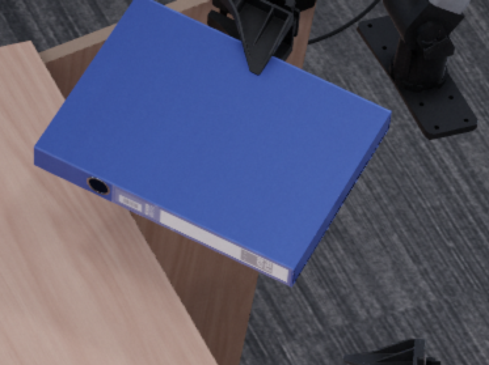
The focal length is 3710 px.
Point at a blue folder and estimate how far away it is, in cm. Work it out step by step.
Pixel: (258, 155)
Endpoints: (81, 75), (344, 200)
Size in pixels = sqrt((344 - 81)^2 + (200 - 75)^2) = 291 px
True size: about 32.3 cm
Distance = focal length * true size / size in pixels = 3710 * 32.3 / 291 = 411.8 cm
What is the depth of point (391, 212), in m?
5.54
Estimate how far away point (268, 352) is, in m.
5.30
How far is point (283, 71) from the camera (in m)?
4.08
